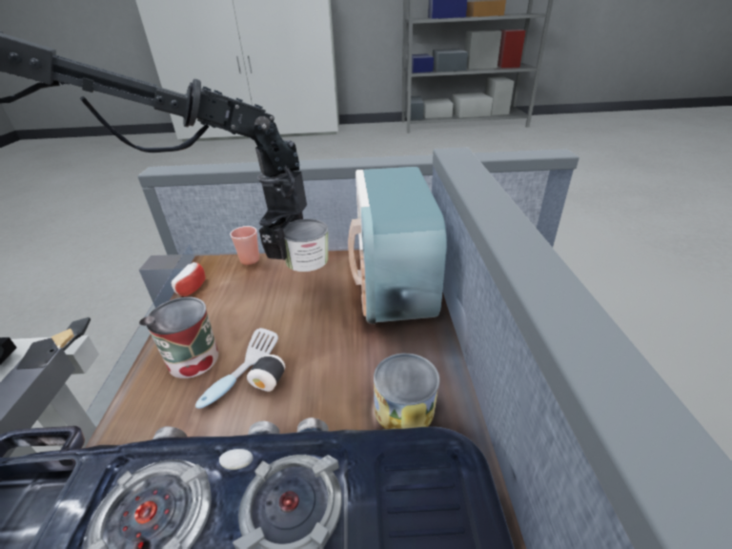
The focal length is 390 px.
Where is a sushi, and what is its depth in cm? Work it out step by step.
Pixel: (271, 367)
Opposite edges: (256, 387), (277, 356)
Size in the image = √((277 − 256)² + (387 − 356)²) = 37 px
Physical size ≈ 4.0 cm
Depth = focal length × physical size ÷ size in the image = 390 × 4.0 ÷ 37 = 42.2 cm
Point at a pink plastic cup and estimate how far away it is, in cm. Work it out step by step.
Pixel: (245, 253)
Opposite edges: (241, 226), (253, 263)
Size in the image = √((253 − 241)² + (263 − 226)²) = 39 px
Physical size ≈ 6.5 cm
Depth = focal length × physical size ÷ size in the image = 390 × 6.5 ÷ 39 = 65.0 cm
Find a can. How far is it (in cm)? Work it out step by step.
Pixel: (312, 256)
Opposite edges: (285, 245), (327, 245)
Size in the image = 327 − 285 = 42 px
Physical size ≈ 5.7 cm
Depth = focal length × physical size ÷ size in the image = 390 × 5.7 ÷ 42 = 52.9 cm
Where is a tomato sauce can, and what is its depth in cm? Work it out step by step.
Pixel: (190, 325)
Opposite edges: (164, 302), (207, 370)
Size in the image = √((207 − 164)² + (370 − 302)²) = 80 px
Physical size ≈ 9.5 cm
Depth = focal length × physical size ÷ size in the image = 390 × 9.5 ÷ 80 = 46.3 cm
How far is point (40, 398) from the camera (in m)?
0.472
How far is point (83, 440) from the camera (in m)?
0.360
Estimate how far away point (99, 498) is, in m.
0.307
